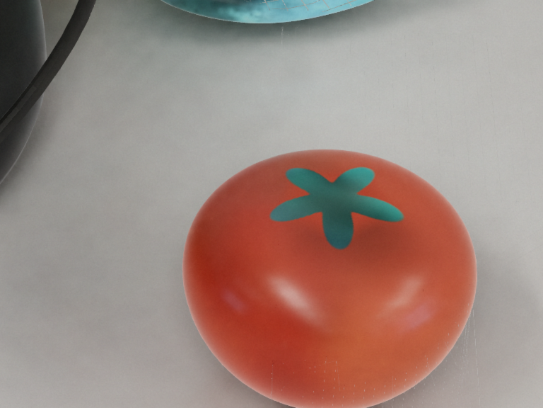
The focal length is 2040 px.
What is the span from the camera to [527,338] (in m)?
0.462

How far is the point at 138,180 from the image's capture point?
49.8 centimetres

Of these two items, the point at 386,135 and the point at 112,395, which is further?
the point at 386,135

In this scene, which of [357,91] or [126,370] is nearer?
[126,370]

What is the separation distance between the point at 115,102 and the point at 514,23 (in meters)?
0.113

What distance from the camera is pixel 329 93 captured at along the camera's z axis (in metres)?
0.527

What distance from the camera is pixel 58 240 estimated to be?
1.576 ft

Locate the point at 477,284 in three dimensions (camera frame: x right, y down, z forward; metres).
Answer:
(0.048, 0.019, 0.475)

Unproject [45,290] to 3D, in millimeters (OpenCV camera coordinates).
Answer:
(-52, 20, 467)

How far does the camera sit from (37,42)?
50.4 cm

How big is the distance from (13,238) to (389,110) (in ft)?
0.348

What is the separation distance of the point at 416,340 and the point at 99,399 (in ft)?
0.248

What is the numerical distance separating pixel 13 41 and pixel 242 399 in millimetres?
110

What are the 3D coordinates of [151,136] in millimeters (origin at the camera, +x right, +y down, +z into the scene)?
(-30, -17, 511)

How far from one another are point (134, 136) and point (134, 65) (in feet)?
0.097

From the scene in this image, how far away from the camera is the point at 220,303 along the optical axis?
41.2 cm

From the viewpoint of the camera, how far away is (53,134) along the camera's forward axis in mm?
510

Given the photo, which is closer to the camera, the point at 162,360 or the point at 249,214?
the point at 249,214

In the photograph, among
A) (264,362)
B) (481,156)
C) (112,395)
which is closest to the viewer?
(264,362)

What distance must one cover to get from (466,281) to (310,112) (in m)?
0.114

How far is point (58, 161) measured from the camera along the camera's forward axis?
0.502 m

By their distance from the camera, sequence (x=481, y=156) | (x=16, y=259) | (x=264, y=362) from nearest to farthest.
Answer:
(x=264, y=362), (x=16, y=259), (x=481, y=156)

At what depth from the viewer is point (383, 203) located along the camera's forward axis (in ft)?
1.370
